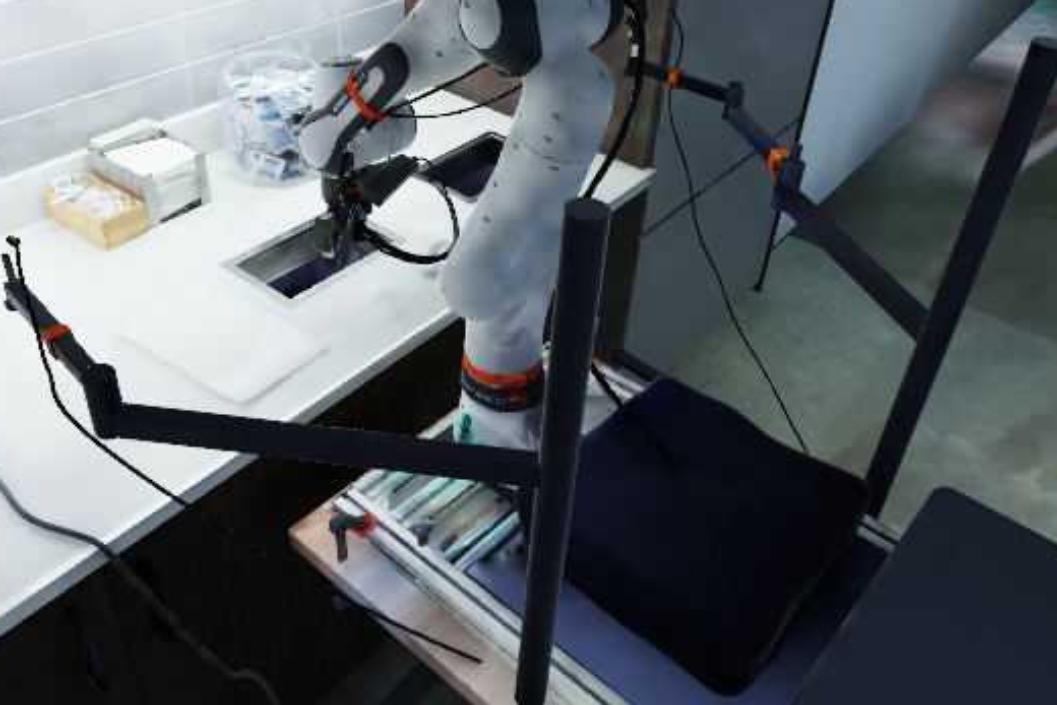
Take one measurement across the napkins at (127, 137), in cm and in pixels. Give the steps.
Real size: about 13.1 cm
Opposite edges: (93, 150), (158, 126)
Size in the image = sqrt((158 - 93)^2 + (150 - 126)^2) = 69 px
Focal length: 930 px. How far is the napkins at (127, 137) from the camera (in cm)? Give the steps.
Distance from the camera = focal length * real size / size in the image = 930 * 13.1 / 69 = 176.6 cm
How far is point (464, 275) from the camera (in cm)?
113.6
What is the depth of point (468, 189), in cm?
236.6
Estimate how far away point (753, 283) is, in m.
3.089
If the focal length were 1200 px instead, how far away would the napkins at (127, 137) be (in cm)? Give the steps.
Distance from the camera = focal length * real size / size in the image = 1200 * 13.1 / 69 = 227.8 cm
